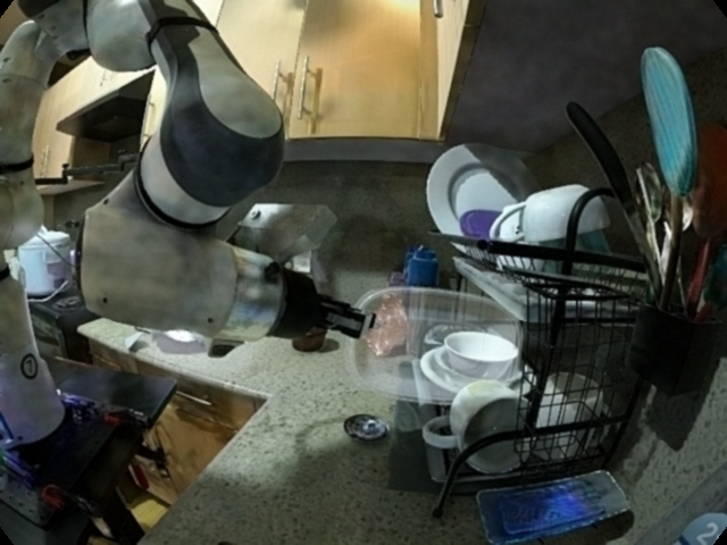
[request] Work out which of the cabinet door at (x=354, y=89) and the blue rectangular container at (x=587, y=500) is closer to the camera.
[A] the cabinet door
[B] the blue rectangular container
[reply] B
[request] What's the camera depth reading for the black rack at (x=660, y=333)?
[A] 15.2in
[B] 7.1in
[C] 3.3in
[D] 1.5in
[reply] B
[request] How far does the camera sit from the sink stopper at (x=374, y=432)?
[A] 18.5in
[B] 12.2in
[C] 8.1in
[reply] A
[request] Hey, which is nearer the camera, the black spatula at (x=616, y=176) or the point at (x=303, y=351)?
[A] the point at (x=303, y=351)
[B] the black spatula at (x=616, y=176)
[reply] B
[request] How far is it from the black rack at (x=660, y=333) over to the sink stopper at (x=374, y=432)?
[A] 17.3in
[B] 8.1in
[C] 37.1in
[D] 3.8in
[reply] A
